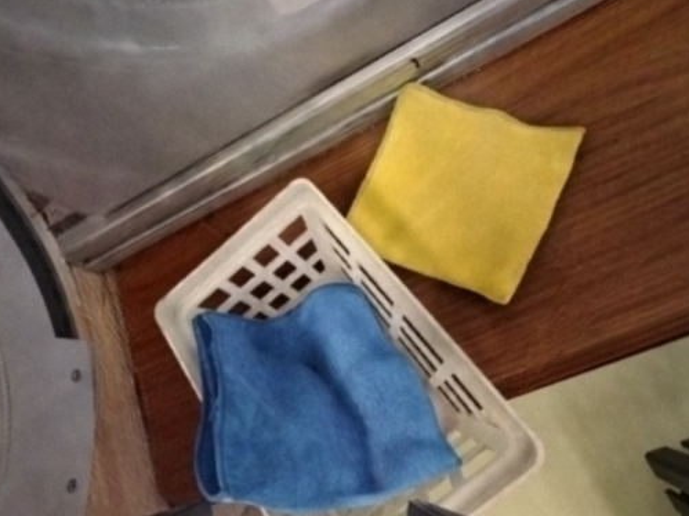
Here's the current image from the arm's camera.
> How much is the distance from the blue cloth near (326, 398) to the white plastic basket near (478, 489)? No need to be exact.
My estimate is 7 cm.
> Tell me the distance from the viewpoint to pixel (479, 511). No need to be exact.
The depth is 14 cm.
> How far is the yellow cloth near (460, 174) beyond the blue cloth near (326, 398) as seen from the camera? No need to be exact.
It's 5 cm farther away.
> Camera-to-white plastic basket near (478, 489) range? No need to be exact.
Somewhere near 15 cm.
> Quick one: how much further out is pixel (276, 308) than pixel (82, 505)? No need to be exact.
Pixel (276, 308) sits 10 cm further back.
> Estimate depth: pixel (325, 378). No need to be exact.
The camera is 20 cm from pixel (325, 378).
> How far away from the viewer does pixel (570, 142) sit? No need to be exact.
Around 22 cm.
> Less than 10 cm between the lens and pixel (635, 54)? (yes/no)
No
